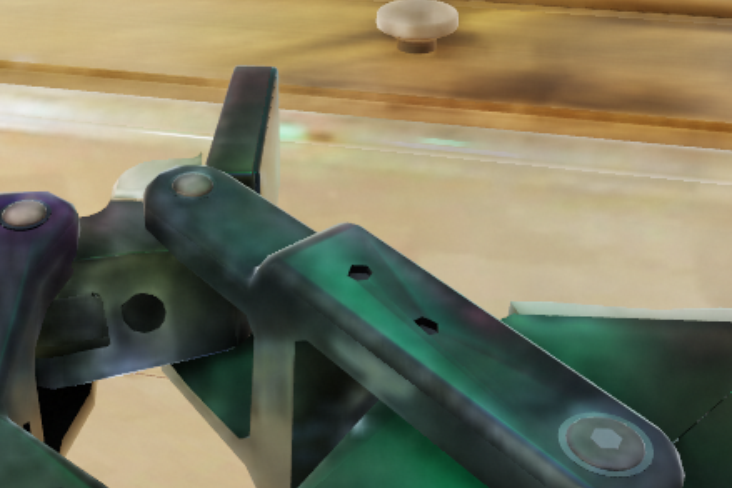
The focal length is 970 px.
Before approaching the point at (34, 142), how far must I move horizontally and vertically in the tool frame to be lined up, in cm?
left: 11.8; down: 5.3
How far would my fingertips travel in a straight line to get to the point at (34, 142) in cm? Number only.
15.3
